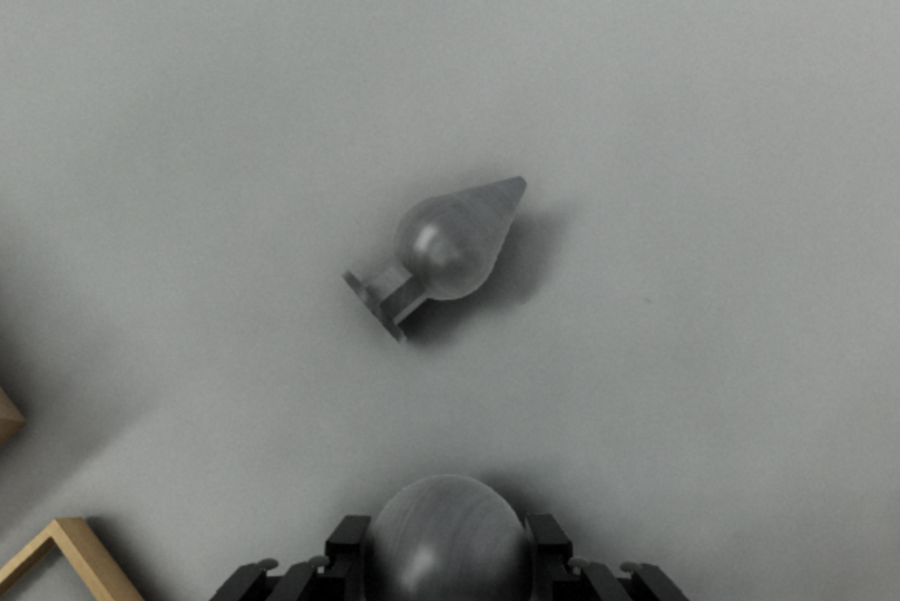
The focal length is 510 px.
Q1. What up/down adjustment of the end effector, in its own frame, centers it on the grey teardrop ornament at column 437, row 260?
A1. up: 3.0in

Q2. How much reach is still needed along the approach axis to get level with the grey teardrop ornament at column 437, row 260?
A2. 0.3in

